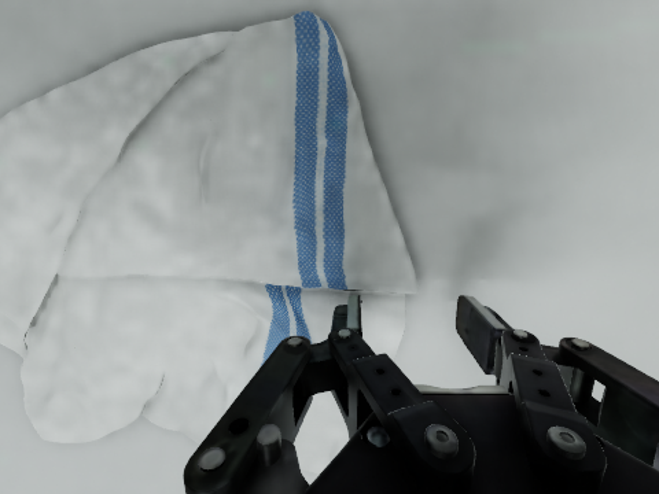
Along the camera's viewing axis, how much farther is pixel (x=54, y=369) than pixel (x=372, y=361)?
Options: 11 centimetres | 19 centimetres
11 centimetres
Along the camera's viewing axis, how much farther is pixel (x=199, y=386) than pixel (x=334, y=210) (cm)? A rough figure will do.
4 centimetres
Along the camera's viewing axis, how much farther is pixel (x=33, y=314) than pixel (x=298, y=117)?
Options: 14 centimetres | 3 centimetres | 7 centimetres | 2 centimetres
3 centimetres
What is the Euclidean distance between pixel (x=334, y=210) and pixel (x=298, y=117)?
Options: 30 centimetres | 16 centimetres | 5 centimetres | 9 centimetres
5 centimetres
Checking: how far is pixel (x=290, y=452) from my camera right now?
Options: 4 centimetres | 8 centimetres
8 centimetres
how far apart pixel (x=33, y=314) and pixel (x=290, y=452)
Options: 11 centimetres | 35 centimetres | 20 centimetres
20 centimetres
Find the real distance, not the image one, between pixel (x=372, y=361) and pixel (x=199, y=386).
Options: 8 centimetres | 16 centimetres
16 centimetres
